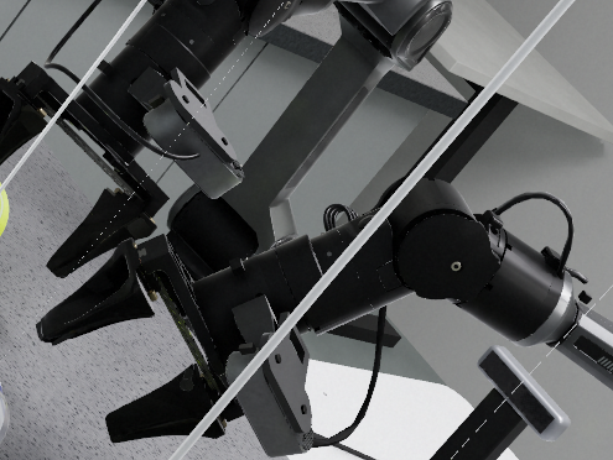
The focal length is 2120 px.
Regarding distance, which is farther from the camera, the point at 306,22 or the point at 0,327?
the point at 306,22

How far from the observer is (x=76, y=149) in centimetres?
285.0

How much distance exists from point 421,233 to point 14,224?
491mm

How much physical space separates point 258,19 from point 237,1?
1.9cm

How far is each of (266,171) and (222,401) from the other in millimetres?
907

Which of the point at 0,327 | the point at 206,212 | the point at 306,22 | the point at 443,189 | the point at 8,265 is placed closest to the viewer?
the point at 443,189

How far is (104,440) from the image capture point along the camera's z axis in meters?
1.462

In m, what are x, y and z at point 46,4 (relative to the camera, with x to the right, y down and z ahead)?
(-0.322, -0.280, 2.622)

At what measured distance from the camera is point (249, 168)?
5.920ft

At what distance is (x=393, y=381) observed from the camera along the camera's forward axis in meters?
2.301

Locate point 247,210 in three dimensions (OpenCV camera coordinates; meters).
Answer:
(-0.051, -0.016, 1.811)

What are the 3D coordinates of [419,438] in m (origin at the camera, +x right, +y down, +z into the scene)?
(0.117, 0.217, 2.209)

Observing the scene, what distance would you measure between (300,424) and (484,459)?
1.481ft

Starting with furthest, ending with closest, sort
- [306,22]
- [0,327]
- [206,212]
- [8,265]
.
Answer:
[306,22] → [206,212] → [8,265] → [0,327]

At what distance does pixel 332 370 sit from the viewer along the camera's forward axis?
2.200m

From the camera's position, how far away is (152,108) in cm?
141.0

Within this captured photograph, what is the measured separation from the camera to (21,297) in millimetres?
1564

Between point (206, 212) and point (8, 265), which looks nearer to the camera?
point (8, 265)

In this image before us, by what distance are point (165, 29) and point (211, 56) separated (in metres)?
0.036

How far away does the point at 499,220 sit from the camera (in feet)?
4.316

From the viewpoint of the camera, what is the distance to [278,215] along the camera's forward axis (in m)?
1.807

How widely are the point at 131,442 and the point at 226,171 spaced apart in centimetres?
22.2

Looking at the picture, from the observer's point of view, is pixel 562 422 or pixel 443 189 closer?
pixel 443 189
